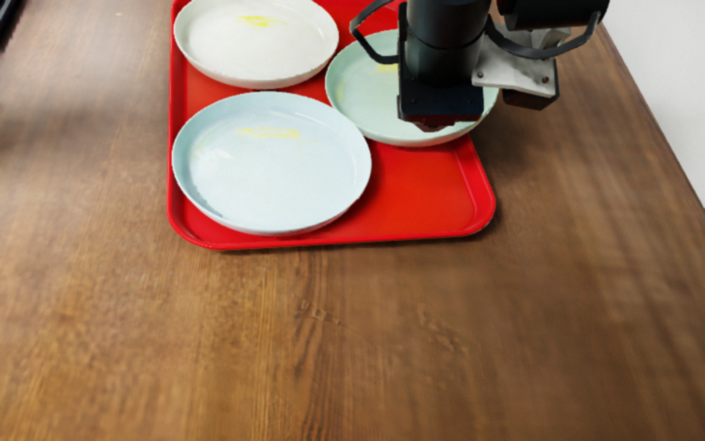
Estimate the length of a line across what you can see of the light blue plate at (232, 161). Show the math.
True size ≈ 18.6 cm
Opposite edges: (171, 164), (371, 164)
Apparent size = 371 - 171 = 200 px
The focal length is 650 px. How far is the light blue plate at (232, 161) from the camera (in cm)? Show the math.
Depth = focal length × true size / apparent size = 650 × 18.6 / 200 = 60.5 cm
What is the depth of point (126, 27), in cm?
75.0
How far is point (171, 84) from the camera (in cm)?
66.4
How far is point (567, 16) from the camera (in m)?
0.422
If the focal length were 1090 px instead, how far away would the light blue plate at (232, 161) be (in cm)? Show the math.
Depth = focal length × true size / apparent size = 1090 × 18.6 / 200 = 101.4 cm
